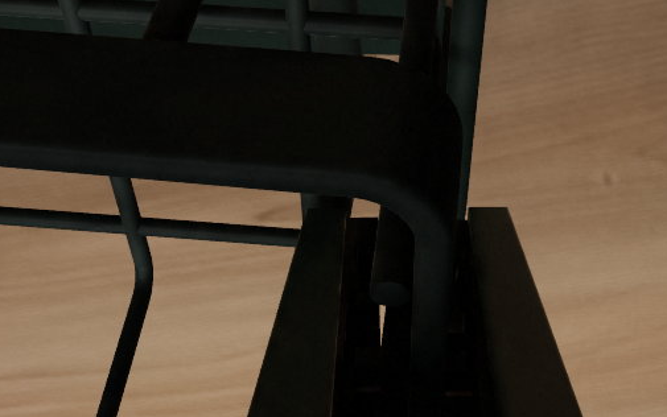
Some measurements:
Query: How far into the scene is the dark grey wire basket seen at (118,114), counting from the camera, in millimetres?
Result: Around 59 mm.
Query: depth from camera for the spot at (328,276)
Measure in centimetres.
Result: I'd say 9.2 cm.
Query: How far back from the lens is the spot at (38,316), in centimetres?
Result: The camera is 28.9 cm from the spot at (38,316).
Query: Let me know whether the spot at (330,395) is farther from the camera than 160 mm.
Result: no
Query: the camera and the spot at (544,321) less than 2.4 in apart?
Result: no
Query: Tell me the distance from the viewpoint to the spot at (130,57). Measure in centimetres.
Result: About 6.2 cm from the camera.
